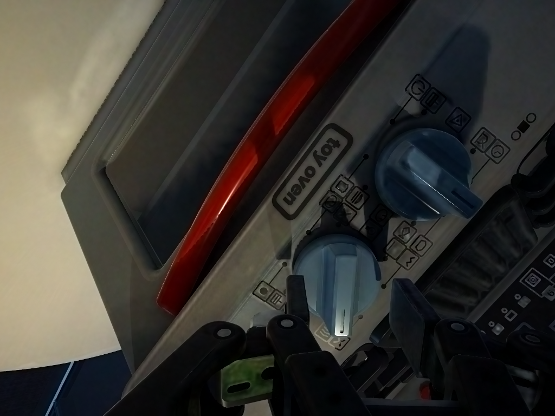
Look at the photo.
Operator: Tell me how far into the scene the surface at 87,52 sits, measured from the camera. Measure in cm. No need to be exact. Leave out the unit.
Robot: 39
Operator: What is the direct line distance between the surface at 283,338 and the surface at 71,10 (cm)? No need to be exact. Leave out the unit.
Robot: 38
Operator: Tell me the distance between the camera and the surface at 85,47. Measure in cm. No need to be exact. Leave out the unit.
Robot: 39
Operator: From where this photo was taken, how far away is the surface at 71,10 (cm)? No need to be exact. Leave out the unit.
Robot: 36
Operator: Depth order question: does the surface at 476,222 come after the surface at 283,338 going away from the camera?
Robot: Yes.
Operator: Is the surface at 521,319 nearer the camera than the surface at 298,342, or is it the reverse?
Robot: surface at 298,342
